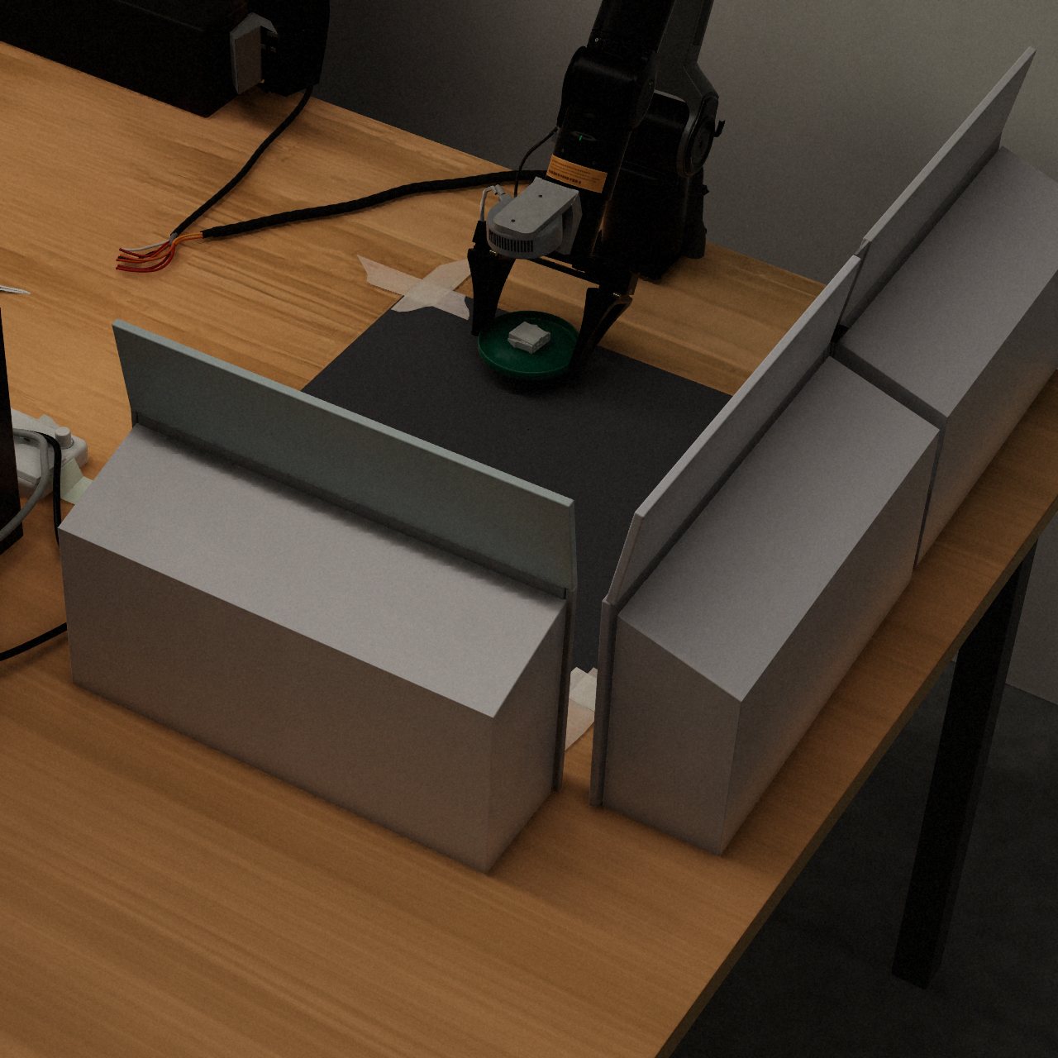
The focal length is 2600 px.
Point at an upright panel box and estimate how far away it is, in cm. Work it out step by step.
Location: (193, 572)
Endpoints: (73, 505), (568, 702)
Span in the image = sqrt((568 - 73)^2 + (702 - 505)^2) = 533 px
Physical span: about 36.7 cm
Depth = focal length * physical span / span in the image = 2600 * 36.7 / 533 = 179.0 cm
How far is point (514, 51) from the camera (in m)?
2.881
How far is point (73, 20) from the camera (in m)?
2.500
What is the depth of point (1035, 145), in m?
2.598
